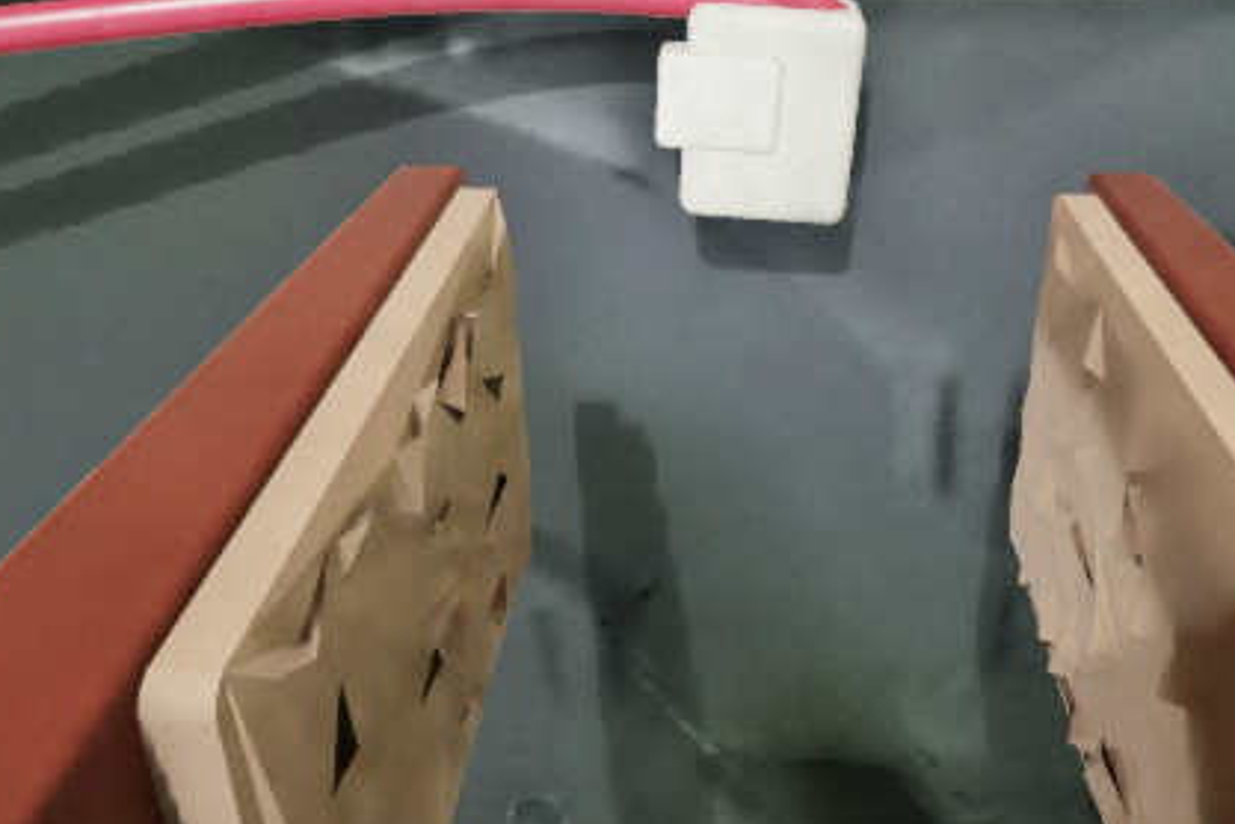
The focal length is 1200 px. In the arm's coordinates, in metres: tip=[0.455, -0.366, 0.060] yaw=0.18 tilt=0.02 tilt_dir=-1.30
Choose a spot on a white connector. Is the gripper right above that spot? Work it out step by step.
White connector: pixel (768, 140)
Spot straight below the gripper: (769, 218)
Gap right in the image ~ 0.000 m
Gap up in the image ~ 0.007 m
Image right, in the arm's axes = (cos(yaw), sin(yaw)) = (cos(0.18), sin(0.18)) = (0.984, 0.179)
Image up, in the arm's axes = (-sin(yaw), cos(yaw)) = (-0.179, 0.984)
Move = gap right * image right + gap up * image up = 0.000 * (0.984, 0.179) + 0.007 * (-0.179, 0.984) = (-0.001, 0.007) m
Goal = tip + move = (0.455, -0.366) + (-0.001, 0.007) = (0.454, -0.359) m
Length of the move = sqrt((-0.001)**2 + 0.007**2) = 0.007 m
Lined up (within 0.02 m)? 0.007 < 0.02, so yes
